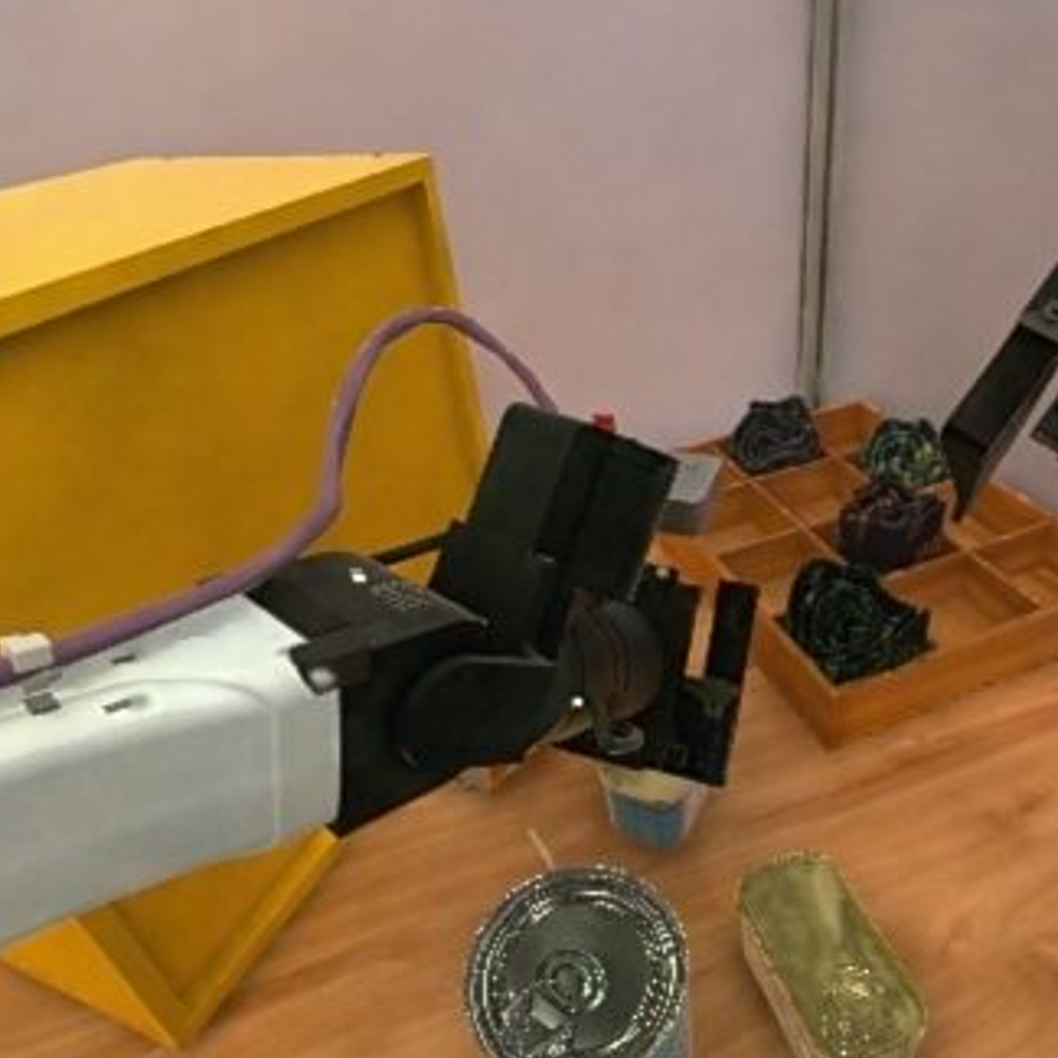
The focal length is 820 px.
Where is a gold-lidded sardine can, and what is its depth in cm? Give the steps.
Location: (850, 971)
Opposite edges: (770, 1004), (887, 946)
Span in pixels = √((887 - 770)² + (1004 - 946)²) = 131 px
Actual span ≈ 6.2 cm
Distance = focal length · actual span / span in pixels = 820 · 6.2 / 131 = 38.8 cm
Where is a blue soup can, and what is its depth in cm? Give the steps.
Location: (612, 1020)
Opposite edges: (477, 1043), (691, 1030)
Span in pixels = √((691 - 477)² + (1043 - 1030)²) = 214 px
Actual span ≈ 8.1 cm
Distance = focal length · actual span / span in pixels = 820 · 8.1 / 214 = 31.0 cm
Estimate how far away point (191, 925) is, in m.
0.412
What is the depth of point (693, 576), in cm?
67.6
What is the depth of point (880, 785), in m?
0.507
